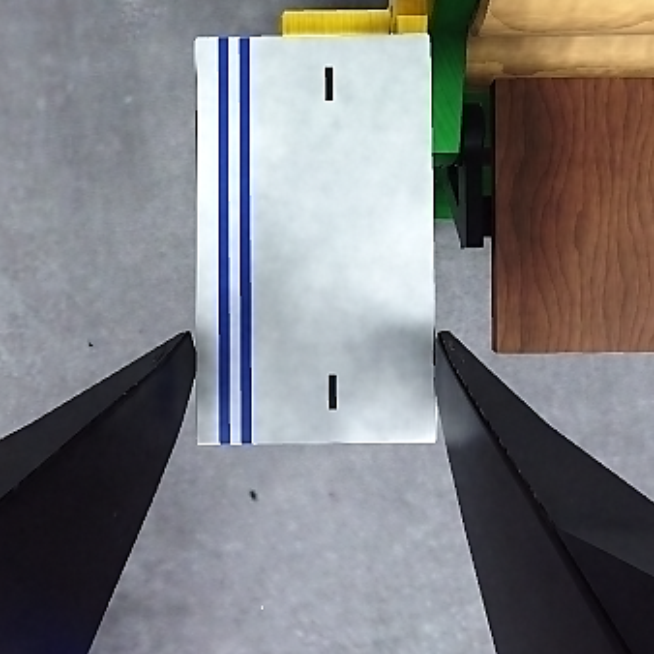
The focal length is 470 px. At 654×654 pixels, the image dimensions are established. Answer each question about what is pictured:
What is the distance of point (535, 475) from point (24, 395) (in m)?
0.288

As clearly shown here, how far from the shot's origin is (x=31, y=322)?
27.3cm

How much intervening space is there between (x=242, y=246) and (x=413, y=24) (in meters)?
0.076

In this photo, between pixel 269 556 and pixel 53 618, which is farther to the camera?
pixel 269 556

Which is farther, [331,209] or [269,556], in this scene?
[269,556]

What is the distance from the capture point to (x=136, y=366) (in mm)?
96

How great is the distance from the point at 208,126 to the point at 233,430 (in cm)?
7.1

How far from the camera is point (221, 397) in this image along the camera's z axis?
0.373 feet

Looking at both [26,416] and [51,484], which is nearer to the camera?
[51,484]

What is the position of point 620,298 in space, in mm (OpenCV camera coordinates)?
(99, -10, 149)

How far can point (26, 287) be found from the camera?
0.891 ft

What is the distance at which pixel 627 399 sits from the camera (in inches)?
9.74

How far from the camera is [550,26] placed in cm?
11.9

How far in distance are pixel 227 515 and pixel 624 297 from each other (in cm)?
22.6

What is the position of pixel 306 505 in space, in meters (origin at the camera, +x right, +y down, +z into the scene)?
(-0.009, 0.094, 0.270)

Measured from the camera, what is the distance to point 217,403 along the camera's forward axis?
0.114 metres

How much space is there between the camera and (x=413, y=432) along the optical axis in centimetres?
11.0
